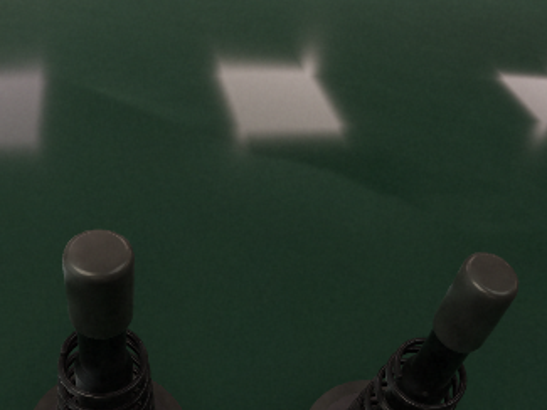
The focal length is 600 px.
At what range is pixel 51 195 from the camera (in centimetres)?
19.4

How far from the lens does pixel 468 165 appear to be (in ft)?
0.82

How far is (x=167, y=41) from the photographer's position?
28.8 cm

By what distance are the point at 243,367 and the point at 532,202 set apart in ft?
0.48

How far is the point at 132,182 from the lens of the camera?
0.21m

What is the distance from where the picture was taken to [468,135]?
10.52 inches

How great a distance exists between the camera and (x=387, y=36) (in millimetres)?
333

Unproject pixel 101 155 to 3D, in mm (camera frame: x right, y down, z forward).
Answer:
(-63, -18, 214)

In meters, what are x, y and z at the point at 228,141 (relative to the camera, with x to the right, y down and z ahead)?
(-0.017, -0.024, 0.232)

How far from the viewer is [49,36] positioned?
278mm

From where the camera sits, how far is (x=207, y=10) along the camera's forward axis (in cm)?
32.2

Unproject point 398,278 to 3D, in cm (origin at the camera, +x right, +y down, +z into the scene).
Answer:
(4.1, 2.3, 19.3)

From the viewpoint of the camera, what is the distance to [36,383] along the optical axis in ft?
0.47
